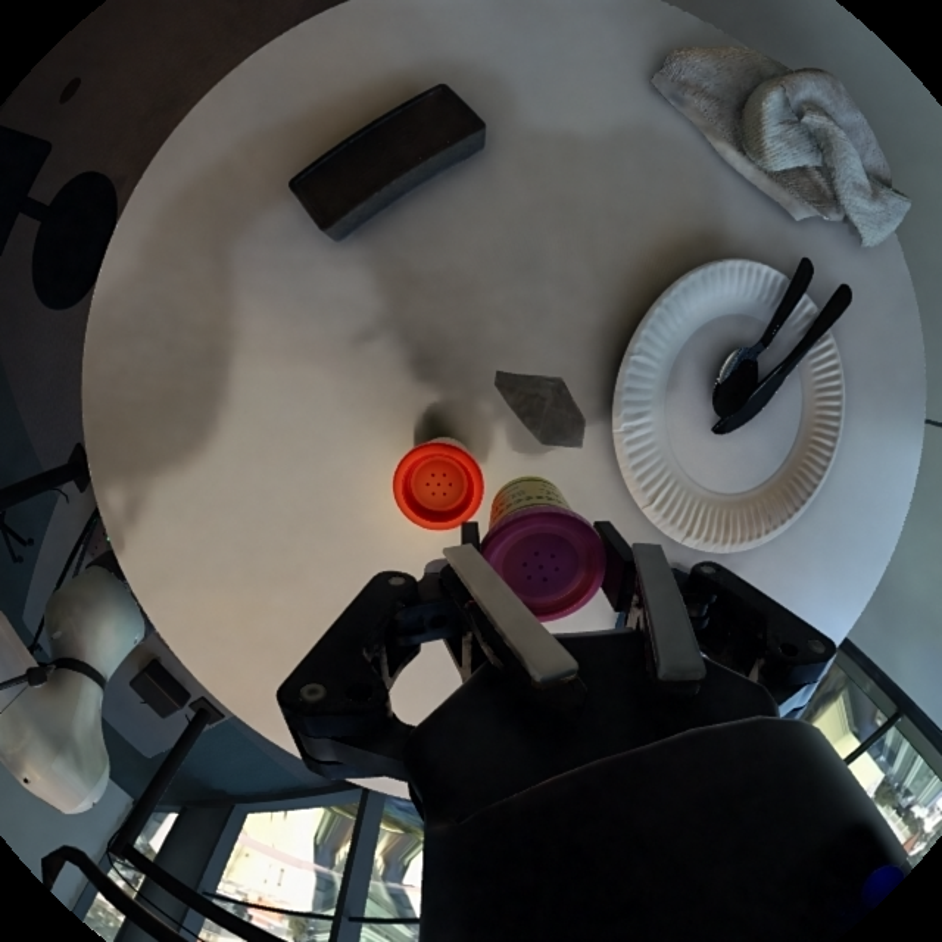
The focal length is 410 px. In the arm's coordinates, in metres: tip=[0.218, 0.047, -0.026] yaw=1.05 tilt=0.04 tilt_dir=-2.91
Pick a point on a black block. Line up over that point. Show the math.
Black block: pixel (402, 158)
Where the gripper would land: (525, 513)
Offset right in the picture ~ -0.073 m
Offset up in the picture ~ 0.205 m
Picture right, in the arm's axes = (cos(yaw), sin(yaw)) = (cos(1.05), sin(1.05)) = (0.498, 0.867)
Picture up, in the arm's axes = (-sin(yaw), cos(yaw)) = (-0.867, 0.498)
Move = offset right * picture right + offset up * picture up = -0.073 * (0.498, 0.867) + 0.205 * (-0.867, 0.498) = (-0.214, 0.039) m
New position = tip + move = (0.218, 0.047) + (-0.214, 0.039) = (0.004, 0.086) m
Distance to move = sqrt((-0.214)**2 + 0.039**2) = 0.218 m
Lined up before the move (within 0.02 m)? 0.218 >= 0.02, so no
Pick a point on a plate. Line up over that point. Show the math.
Plate: pixel (766, 471)
Where the gripper would land: (525, 513)
Offset right in the picture ~ 0.215 m
Offset up in the picture ~ 0.002 m
Picture right, in the arm's axes = (cos(yaw), sin(yaw)) = (cos(1.05), sin(1.05)) = (0.498, 0.867)
Picture up, in the arm's axes = (-sin(yaw), cos(yaw)) = (-0.867, 0.498)
Move = offset right * picture right + offset up * picture up = 0.215 * (0.498, 0.867) + 0.002 * (-0.867, 0.498) = (0.105, 0.187) m
New position = tip + move = (0.218, 0.047) + (0.105, 0.187) = (0.323, 0.234) m
Distance to move = sqrt(0.105**2 + 0.187**2) = 0.214 m
Lined up before the move (within 0.02 m)? 0.214 >= 0.02, so no
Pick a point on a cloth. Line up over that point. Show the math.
Cloth: pixel (754, 127)
Where the gripper would land: (525, 513)
Offset right in the picture ~ 0.181 m
Offset up in the picture ~ 0.278 m
Picture right, in the arm's axes = (cos(yaw), sin(yaw)) = (cos(1.05), sin(1.05)) = (0.498, 0.867)
Picture up, in the arm's axes = (-sin(yaw), cos(yaw)) = (-0.867, 0.498)
Move = offset right * picture right + offset up * picture up = 0.181 * (0.498, 0.867) + 0.278 * (-0.867, 0.498) = (-0.151, 0.295) m
New position = tip + move = (0.218, 0.047) + (-0.151, 0.295) = (0.067, 0.342) m
Distance to move = sqrt((-0.151)**2 + 0.295**2) = 0.331 m
Lined up before the move (within 0.02 m)? 0.331 >= 0.02, so no
